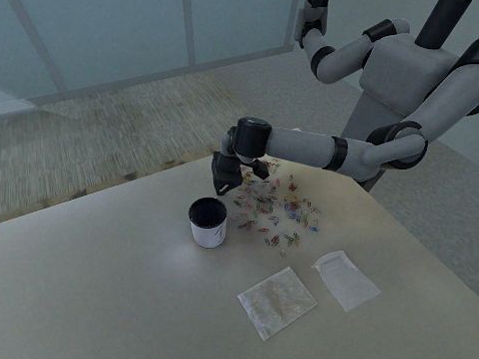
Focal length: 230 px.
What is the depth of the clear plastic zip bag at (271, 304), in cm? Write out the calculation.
Actual span ≈ 14.2 cm
Edge pixels: (250, 318), (303, 284)
Span in the image = √((303 − 250)² + (318 − 284)²) = 63 px
Distance = focal length × actual span ÷ span in the image = 230 × 14.2 ÷ 63 = 51.8 cm
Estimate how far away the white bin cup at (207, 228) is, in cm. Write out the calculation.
Actual span ≈ 12.3 cm
Edge pixels: (207, 197), (207, 248)
Span in the image = 248 − 197 = 51 px
Distance = focal length × actual span ÷ span in the image = 230 × 12.3 ÷ 51 = 55.5 cm
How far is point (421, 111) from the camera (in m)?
0.442
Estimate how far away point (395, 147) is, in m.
0.408
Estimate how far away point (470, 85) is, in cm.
41.8
